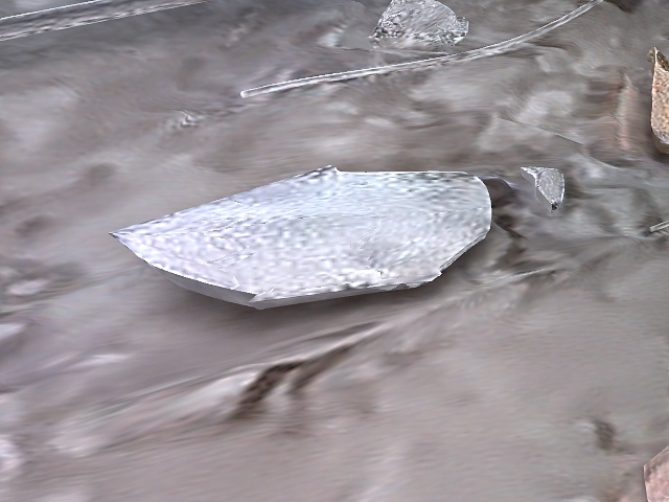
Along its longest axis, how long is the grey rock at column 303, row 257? around 18.2 cm
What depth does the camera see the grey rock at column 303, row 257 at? around 59.8 cm
